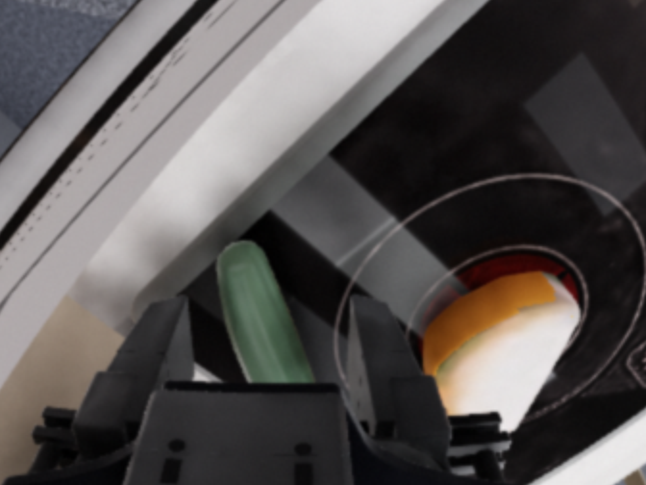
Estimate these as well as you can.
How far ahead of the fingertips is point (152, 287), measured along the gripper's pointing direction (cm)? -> approx. 1.6 cm
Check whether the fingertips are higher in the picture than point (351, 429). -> yes
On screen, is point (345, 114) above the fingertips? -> yes
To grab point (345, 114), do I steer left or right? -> right
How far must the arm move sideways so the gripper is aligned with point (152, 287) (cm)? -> 3.5 cm left
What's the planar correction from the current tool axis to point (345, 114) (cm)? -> 1.9 cm right / 5.9 cm up
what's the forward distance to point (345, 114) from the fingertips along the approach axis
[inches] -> approx. 0.4 in
